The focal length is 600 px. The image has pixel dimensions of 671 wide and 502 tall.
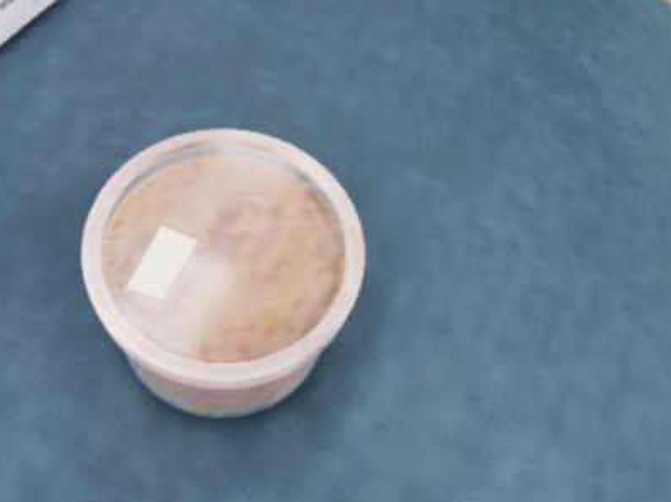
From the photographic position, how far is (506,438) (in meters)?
0.225

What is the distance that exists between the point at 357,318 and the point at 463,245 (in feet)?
0.201

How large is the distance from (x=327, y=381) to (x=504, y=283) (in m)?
0.091

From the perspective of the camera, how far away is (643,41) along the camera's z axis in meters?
0.370

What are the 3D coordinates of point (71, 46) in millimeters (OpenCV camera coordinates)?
(-134, -108, 280)

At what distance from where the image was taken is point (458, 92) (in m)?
0.307

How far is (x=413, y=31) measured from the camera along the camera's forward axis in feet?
1.061

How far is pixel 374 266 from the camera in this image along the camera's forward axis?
0.250 meters

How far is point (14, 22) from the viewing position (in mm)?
272

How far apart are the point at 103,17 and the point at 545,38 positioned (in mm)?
259

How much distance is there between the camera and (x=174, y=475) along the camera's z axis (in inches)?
7.75

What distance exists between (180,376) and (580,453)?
0.170 metres

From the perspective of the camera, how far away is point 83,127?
257 mm

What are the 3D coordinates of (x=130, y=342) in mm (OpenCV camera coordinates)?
(-55, 24, 153)

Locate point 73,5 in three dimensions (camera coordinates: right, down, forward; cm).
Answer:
(-14.2, -13.9, 29.4)

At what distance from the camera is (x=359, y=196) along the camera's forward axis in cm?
26.4
